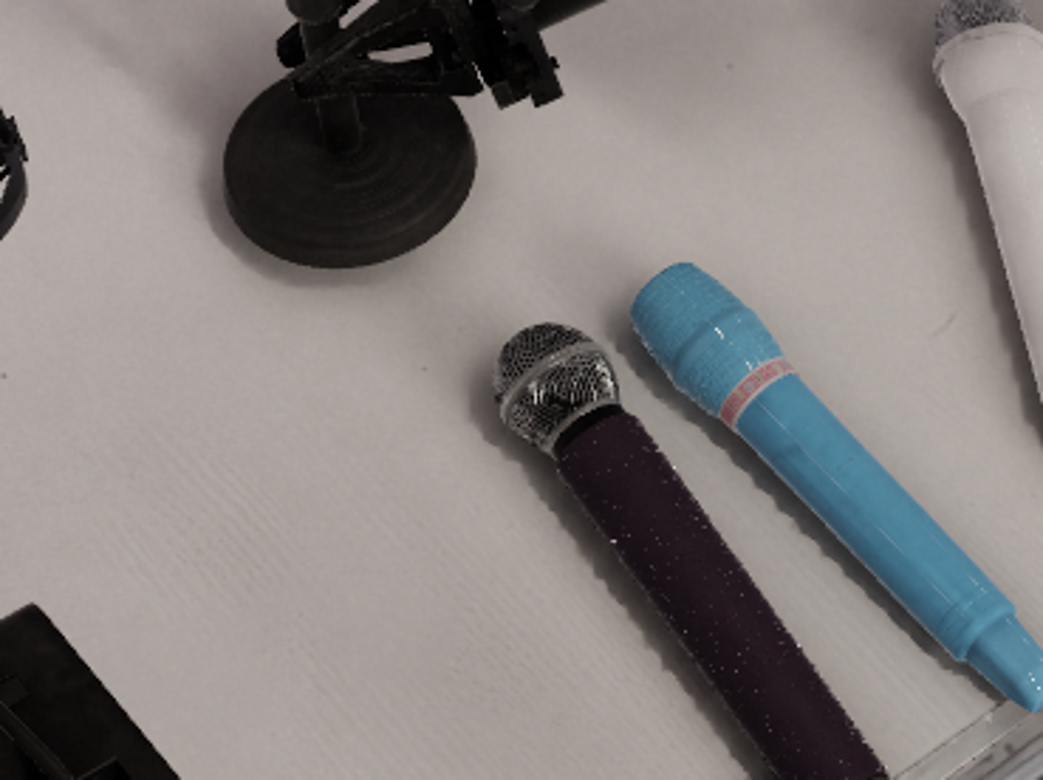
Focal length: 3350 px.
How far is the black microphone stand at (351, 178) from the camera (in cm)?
146.5
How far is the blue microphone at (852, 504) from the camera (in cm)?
135.9
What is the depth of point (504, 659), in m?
1.344
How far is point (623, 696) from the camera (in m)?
1.333
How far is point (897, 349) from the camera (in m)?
1.433
